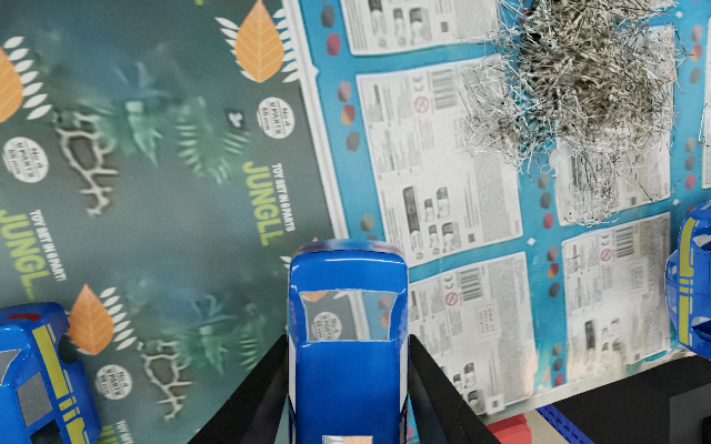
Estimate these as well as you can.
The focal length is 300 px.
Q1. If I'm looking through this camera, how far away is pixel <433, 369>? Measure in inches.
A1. 4.1 inches

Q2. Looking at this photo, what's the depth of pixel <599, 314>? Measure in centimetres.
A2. 25.5 centimetres

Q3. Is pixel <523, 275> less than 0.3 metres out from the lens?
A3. yes

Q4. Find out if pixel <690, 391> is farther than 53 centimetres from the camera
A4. no

